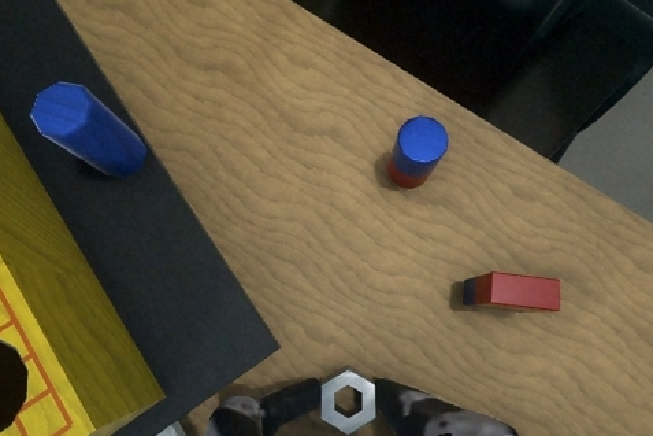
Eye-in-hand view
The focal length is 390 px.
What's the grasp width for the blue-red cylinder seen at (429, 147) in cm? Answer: 2 centimeters
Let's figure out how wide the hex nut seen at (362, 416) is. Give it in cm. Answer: 2 centimeters
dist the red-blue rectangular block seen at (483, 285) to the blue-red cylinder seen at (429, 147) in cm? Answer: 6 centimeters
